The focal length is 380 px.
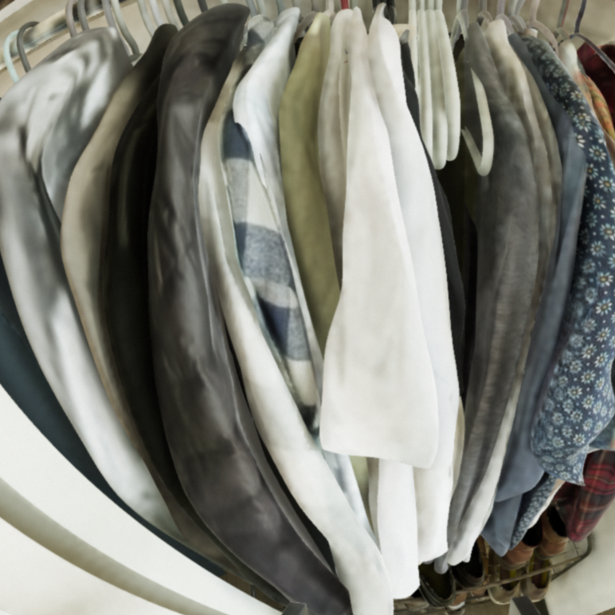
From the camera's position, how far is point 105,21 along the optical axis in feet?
1.527

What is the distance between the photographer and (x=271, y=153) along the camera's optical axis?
20.7cm

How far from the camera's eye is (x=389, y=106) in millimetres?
159

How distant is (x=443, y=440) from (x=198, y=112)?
0.265 metres

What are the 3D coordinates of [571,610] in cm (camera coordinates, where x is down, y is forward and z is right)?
(92.2, 66.8, 74.9)

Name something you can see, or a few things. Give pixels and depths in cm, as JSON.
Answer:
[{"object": "empty white hanger", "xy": [487, 129], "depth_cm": 21.3}, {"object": "checked shirt", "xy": [242, 185], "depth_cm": 20.2}]

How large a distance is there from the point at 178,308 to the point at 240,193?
7.0 centimetres

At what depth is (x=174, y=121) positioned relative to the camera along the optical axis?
18.5cm

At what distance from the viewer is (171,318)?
0.611 ft

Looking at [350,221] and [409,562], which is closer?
[350,221]

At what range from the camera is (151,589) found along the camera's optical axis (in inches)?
8.73

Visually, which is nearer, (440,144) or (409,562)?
(440,144)

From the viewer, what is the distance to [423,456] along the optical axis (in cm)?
23.3

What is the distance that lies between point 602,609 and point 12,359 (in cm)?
125.3

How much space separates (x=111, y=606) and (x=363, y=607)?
246 millimetres

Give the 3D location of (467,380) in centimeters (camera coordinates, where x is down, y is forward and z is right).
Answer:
(6.9, 33.2, 15.1)

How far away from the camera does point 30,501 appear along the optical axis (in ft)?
0.428

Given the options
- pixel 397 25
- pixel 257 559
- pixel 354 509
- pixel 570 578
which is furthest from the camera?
pixel 570 578
